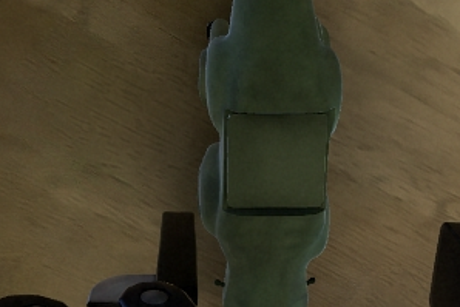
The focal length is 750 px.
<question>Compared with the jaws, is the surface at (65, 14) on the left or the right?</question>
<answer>Left.</answer>
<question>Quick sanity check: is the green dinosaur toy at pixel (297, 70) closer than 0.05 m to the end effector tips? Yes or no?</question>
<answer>No.</answer>
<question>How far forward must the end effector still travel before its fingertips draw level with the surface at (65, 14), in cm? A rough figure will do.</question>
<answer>~11 cm.</answer>
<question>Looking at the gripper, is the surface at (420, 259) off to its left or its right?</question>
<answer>Right.</answer>
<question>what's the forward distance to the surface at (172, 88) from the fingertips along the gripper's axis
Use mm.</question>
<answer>~112 mm.</answer>
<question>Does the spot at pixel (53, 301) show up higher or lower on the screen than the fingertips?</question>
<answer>Lower.</answer>
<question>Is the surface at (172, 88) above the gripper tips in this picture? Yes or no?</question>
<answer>Yes.</answer>
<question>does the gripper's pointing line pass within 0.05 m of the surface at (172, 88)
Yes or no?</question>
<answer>Yes.</answer>
